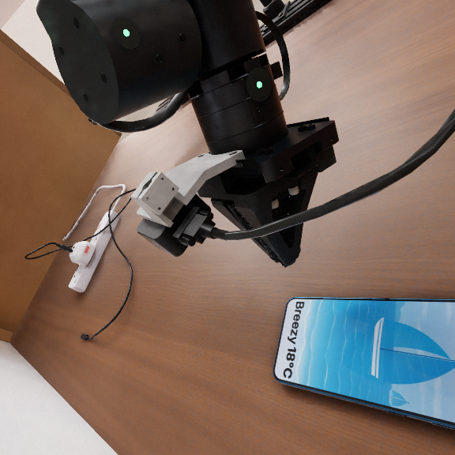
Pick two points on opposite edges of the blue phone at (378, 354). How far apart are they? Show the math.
True size ≈ 7.6 cm
Edge pixels: (378, 409), (379, 297)
Apparent size = √((379 − 378)² + (409 − 297)²) = 112 px
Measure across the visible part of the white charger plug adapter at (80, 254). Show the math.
True size ≈ 5.4 cm
Edge pixels: (76, 262), (87, 241)
Apparent size = √((87 − 76)² + (262 − 241)²) = 24 px
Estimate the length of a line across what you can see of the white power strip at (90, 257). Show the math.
True size ≈ 16.2 cm
Edge pixels: (75, 290), (106, 227)
Apparent size = √((106 − 75)² + (290 − 227)²) = 70 px
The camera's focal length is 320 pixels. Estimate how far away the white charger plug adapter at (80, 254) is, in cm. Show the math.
Depth = focal length × true size ÷ apparent size = 320 × 5.4 ÷ 24 = 72.0 cm
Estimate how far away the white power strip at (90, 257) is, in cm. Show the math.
Depth = focal length × true size ÷ apparent size = 320 × 16.2 ÷ 70 = 74.1 cm
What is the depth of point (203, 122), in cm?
22.1
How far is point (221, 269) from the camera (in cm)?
41.3
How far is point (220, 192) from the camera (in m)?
0.238
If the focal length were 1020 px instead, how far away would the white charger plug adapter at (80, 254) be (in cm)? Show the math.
Depth = focal length × true size ÷ apparent size = 1020 × 5.4 ÷ 24 = 229.5 cm
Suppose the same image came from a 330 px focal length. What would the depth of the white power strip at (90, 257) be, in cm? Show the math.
Depth = focal length × true size ÷ apparent size = 330 × 16.2 ÷ 70 = 76.4 cm
